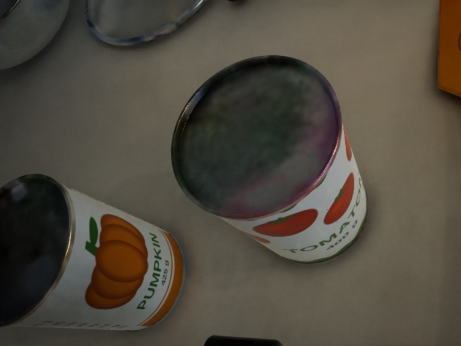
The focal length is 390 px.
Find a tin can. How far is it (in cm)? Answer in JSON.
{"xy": [292, 178], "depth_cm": 15.2}
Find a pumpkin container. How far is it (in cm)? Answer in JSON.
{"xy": [116, 277], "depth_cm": 21.2}
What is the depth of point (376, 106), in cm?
26.4
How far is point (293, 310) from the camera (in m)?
0.237
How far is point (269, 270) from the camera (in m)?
0.252
